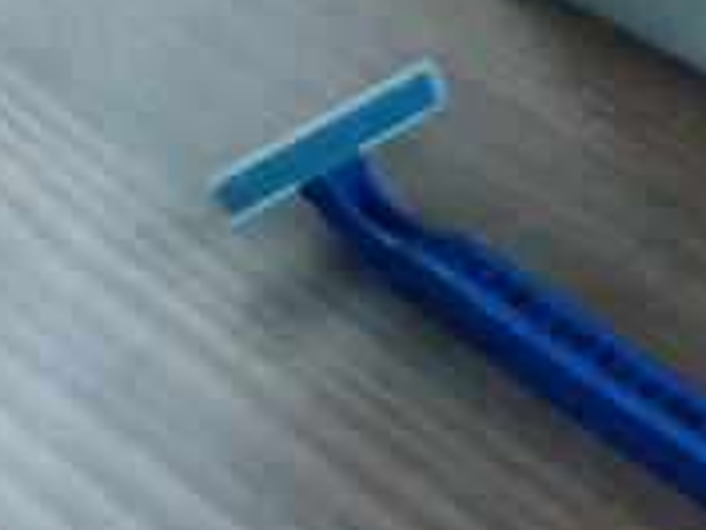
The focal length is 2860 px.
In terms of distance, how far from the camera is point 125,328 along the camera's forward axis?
0.43 metres

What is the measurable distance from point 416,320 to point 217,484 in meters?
0.05

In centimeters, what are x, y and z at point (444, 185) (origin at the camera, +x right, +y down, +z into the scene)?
(1.5, -1.3, 45.8)

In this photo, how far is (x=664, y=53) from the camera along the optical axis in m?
0.49

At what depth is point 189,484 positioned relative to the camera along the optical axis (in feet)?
1.32

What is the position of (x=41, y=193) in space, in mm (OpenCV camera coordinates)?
(-50, -11, 458)

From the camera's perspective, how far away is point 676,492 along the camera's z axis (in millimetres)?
400

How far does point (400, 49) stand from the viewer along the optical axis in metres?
0.49

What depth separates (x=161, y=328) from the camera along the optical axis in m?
0.43

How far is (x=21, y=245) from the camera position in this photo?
44.7 cm

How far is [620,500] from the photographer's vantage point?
0.40m

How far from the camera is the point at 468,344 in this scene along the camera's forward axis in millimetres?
424

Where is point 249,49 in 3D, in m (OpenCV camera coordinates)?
(-0.018, -0.037, 0.489)
